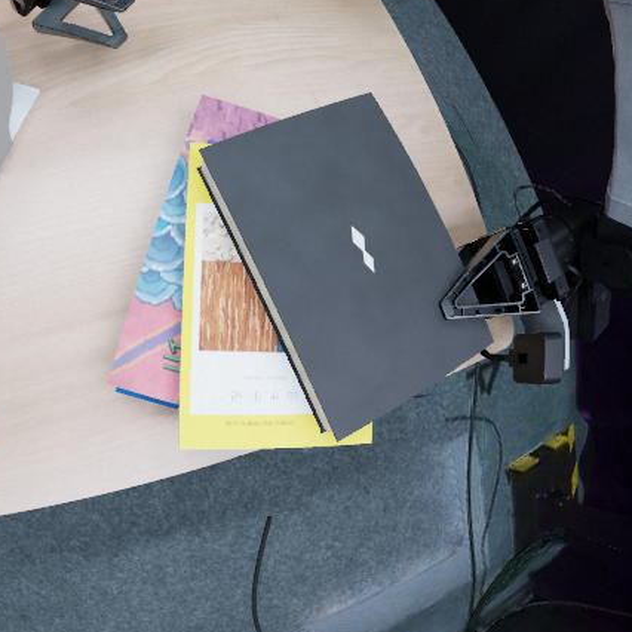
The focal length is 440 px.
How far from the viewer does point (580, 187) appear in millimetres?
1235

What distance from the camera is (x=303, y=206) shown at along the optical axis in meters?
0.288

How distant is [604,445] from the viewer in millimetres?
1399

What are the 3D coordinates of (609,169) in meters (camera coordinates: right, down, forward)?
(0.926, -0.419, 1.118)

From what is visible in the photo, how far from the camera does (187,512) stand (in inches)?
37.47

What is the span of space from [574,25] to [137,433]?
4.896 feet

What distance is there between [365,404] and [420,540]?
1085 mm

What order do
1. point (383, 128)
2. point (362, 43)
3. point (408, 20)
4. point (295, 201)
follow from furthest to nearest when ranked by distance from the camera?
point (408, 20), point (362, 43), point (383, 128), point (295, 201)

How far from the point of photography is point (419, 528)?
1157 mm

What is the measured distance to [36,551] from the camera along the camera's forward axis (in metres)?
0.814

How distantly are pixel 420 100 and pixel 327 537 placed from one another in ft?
3.346

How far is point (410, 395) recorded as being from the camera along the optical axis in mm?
302

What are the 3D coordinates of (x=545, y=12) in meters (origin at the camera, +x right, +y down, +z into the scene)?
(0.772, -0.899, 1.034)

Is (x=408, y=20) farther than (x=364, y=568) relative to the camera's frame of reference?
Yes

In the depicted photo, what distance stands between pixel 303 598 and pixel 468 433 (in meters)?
0.647

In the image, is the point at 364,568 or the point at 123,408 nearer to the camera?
the point at 123,408

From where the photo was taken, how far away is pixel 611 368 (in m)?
1.273
